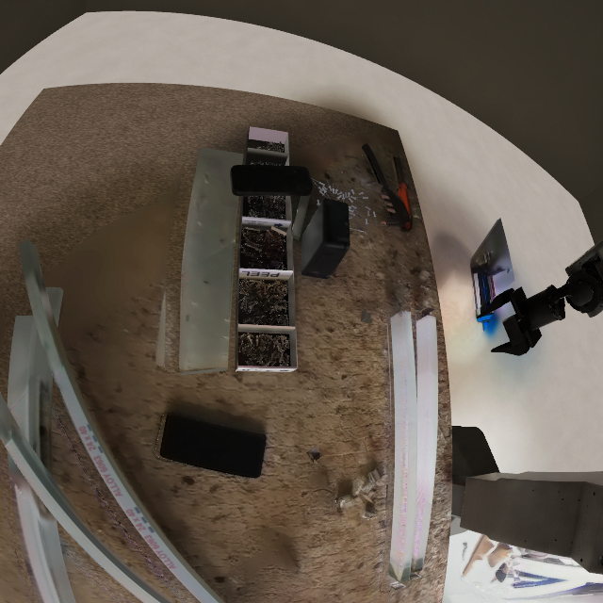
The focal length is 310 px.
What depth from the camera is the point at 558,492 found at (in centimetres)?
42.5

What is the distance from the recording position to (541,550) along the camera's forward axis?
38.6cm

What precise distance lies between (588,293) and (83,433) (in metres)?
0.781

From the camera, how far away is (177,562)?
325 mm

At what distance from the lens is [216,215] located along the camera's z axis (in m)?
0.548

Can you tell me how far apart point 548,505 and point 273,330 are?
74.7 centimetres

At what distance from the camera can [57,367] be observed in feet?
1.201

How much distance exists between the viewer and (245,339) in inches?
20.68

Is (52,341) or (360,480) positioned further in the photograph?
(360,480)

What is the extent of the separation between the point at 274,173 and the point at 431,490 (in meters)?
0.706

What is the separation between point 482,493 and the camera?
637 mm

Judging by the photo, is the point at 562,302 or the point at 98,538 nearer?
the point at 98,538

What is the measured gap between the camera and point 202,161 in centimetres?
59.2

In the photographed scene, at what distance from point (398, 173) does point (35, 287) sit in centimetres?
89.0

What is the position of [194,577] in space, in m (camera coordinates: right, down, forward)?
(-0.167, 0.430, 0.325)

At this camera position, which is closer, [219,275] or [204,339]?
[204,339]

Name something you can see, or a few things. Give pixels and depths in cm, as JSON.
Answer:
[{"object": "long grey aluminium profile", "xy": [75, 526], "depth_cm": 27.1}, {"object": "long grey-green slab", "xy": [209, 264], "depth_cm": 51.3}, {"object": "screw organiser box", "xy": [292, 353], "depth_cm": 52.7}, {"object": "white profile bar", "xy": [403, 351], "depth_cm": 56.7}, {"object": "hand riveter", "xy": [397, 206], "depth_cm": 72.8}, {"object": "black case", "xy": [291, 183], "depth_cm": 59.7}]

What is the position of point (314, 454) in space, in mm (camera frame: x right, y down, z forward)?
(22, 266, 492)
